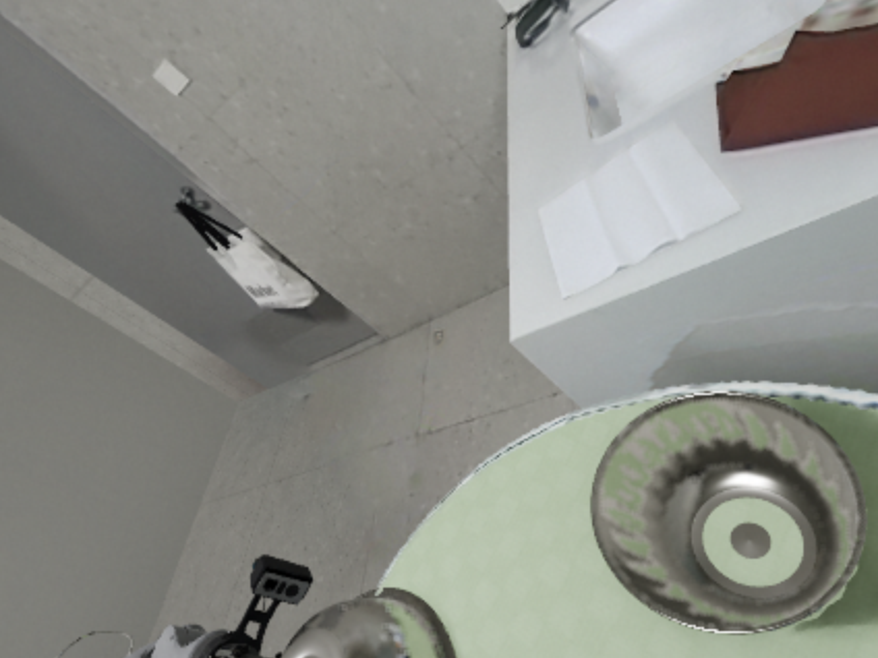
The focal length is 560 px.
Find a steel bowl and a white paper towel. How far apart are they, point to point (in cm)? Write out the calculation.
Steel bowl: at (651, 559), depth ≈ 37.3 cm
White paper towel: at (653, 174), depth ≈ 72.9 cm
Gap in the image plane ≈ 39.1 cm
Depth gap = 72.9 - 37.3 = 35.6 cm
Distance = sqrt(gap in the image plane^2 + depth gap^2) = sqrt(39.1^2 + 35.6^2) = 52.9 cm
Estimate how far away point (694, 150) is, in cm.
70.1
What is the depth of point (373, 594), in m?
0.555
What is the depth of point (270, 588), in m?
0.642
